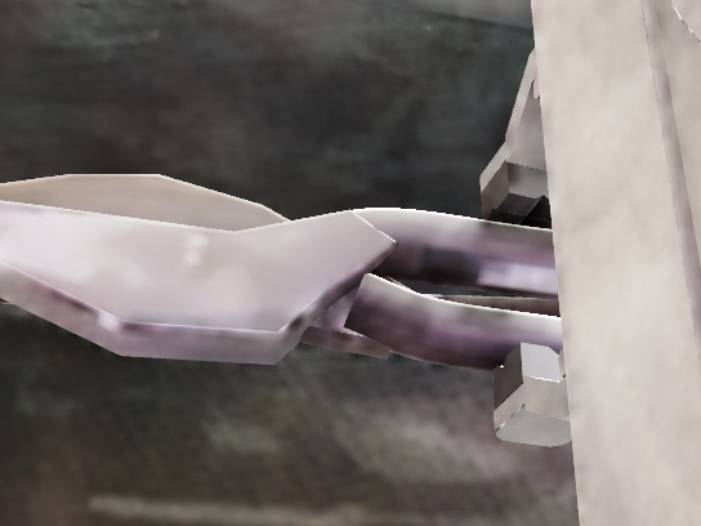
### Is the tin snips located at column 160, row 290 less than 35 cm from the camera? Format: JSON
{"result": true}

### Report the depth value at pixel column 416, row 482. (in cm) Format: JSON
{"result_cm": 28.5}

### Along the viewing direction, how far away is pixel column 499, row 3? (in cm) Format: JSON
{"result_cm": 27.9}

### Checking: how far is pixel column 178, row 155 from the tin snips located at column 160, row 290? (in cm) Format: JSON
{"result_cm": 7.5}

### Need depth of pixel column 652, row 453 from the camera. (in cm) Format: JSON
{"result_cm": 15.6}

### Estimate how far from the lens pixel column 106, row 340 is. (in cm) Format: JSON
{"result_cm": 22.8}

